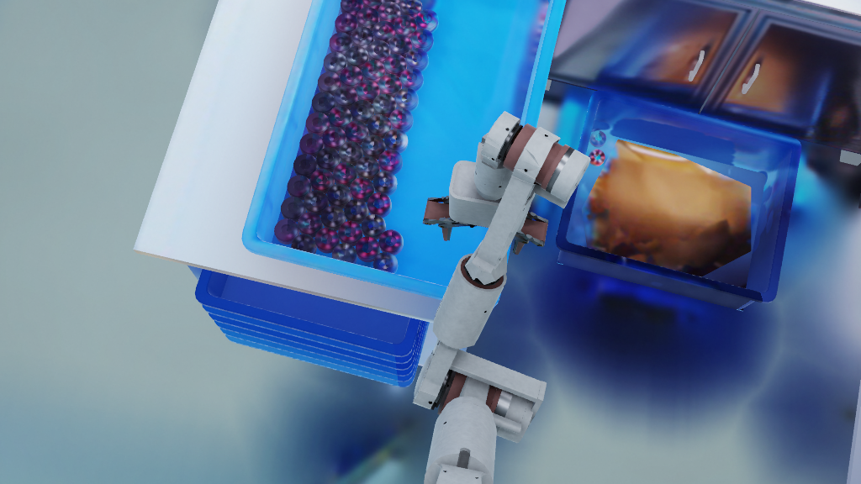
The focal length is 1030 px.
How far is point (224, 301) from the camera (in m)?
1.68
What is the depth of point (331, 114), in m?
1.53
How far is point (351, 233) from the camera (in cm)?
147.5
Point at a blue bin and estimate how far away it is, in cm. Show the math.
Position in the image: (647, 123)
Opposite edges: (660, 289), (703, 115)
Apparent size = √((703 − 660)² + (289 − 115)²) = 179 px
True size ≈ 37.3 cm
Distance = focal length × true size ÷ apparent size = 1030 × 37.3 ÷ 179 = 214.6 cm
